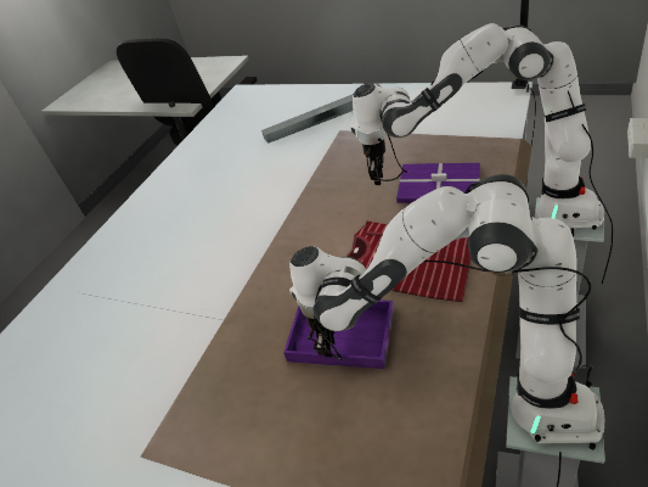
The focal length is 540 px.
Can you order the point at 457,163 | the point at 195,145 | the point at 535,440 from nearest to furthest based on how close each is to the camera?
the point at 535,440, the point at 457,163, the point at 195,145

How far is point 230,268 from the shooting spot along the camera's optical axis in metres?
1.91

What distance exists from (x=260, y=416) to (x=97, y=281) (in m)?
0.90

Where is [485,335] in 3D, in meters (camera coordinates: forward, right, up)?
(1.510, 0.453, -0.257)

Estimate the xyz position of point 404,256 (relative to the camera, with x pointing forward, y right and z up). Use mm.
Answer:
(1077, 160, -25)

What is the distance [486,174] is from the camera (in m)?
2.05

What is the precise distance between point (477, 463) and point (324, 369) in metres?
0.47

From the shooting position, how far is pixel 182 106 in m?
3.05

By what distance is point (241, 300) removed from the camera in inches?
70.00

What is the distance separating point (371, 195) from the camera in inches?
81.66

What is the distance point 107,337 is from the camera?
5.770 ft

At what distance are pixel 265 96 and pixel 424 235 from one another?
2.03 meters

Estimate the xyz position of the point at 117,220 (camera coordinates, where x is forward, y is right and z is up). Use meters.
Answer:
(2.240, -0.844, 0.092)

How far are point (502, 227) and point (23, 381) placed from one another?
59.21 inches

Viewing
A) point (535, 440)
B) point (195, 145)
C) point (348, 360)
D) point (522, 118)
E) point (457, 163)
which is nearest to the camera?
point (535, 440)

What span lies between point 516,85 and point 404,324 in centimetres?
142.8

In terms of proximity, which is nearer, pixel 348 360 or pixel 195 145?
pixel 348 360

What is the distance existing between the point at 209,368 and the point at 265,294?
0.31 metres

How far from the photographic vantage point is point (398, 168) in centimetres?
217.5

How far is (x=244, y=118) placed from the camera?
8.911ft

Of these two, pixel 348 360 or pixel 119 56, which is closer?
pixel 348 360

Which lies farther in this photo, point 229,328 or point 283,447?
point 229,328

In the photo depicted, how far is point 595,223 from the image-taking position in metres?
1.86
